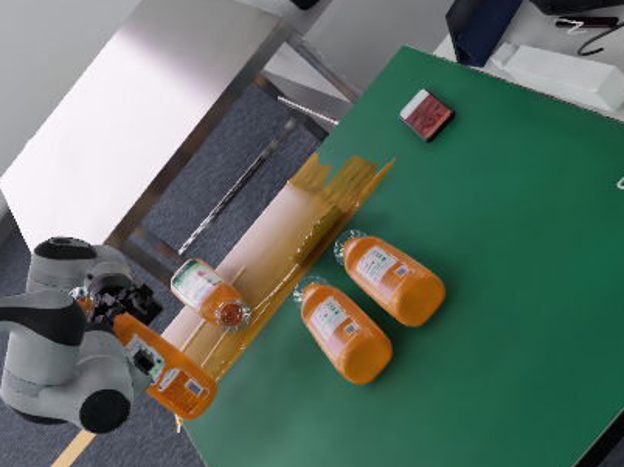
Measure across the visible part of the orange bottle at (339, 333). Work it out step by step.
Real size: about 8.5 cm
Edge pixels: (323, 350), (363, 310)
Size in pixels = sqrt((363 - 323)^2 + (350 - 310)^2) = 57 px
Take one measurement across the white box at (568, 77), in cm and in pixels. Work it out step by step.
Real size: about 6.5 cm
Edge pixels: (563, 97), (575, 57)
Size in pixels = sqrt((575 - 563)^2 + (97 - 57)^2) = 42 px
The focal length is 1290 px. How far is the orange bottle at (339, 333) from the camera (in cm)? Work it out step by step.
Distance = focal length * real size / size in pixels = 1290 * 8.5 / 57 = 192.4 cm
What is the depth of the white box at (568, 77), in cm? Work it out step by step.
Distance = focal length * real size / size in pixels = 1290 * 6.5 / 42 = 199.6 cm
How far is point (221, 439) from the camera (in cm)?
215.3
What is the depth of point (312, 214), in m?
2.377
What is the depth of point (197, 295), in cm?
237.8
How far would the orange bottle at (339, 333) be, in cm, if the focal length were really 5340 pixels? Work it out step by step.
Distance = focal length * real size / size in pixels = 5340 * 8.5 / 57 = 796.3 cm
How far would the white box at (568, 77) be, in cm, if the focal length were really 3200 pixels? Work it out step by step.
Distance = focal length * real size / size in pixels = 3200 * 6.5 / 42 = 495.2 cm
